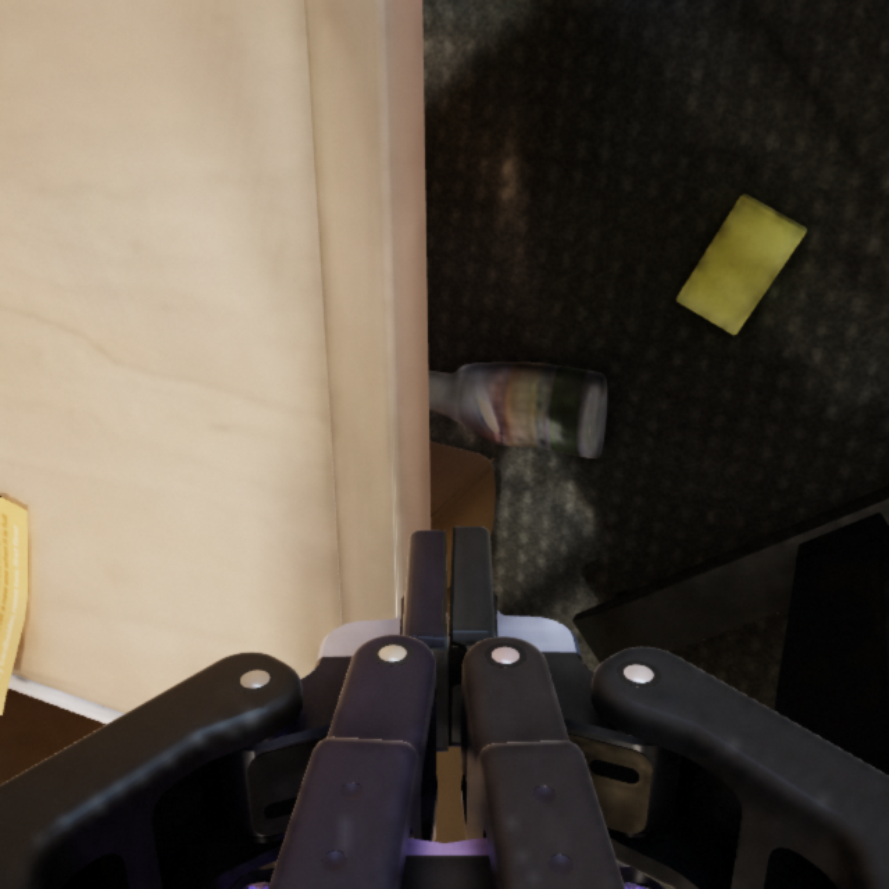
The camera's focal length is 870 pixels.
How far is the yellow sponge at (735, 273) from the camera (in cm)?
78.2
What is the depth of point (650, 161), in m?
0.84
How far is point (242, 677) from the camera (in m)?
0.12
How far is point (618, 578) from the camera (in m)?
1.01
